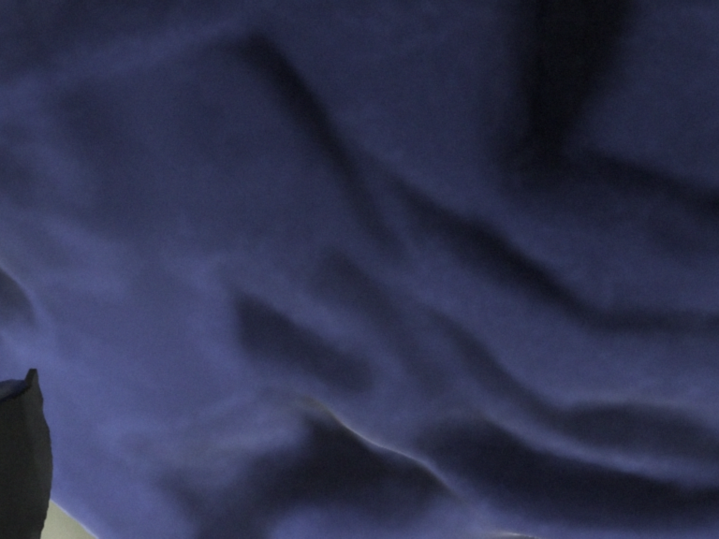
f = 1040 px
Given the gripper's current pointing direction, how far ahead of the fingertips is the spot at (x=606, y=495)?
3.7 cm.

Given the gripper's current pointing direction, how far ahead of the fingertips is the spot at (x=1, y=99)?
2.7 cm.

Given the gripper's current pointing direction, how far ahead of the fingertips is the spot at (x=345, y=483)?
6.0 cm.

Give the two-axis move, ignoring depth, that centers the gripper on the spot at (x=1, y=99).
5.6 cm to the left and 3.0 cm up.

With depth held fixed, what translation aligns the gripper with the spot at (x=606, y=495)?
2.8 cm to the right and 3.9 cm down.

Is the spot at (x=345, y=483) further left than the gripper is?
Yep.

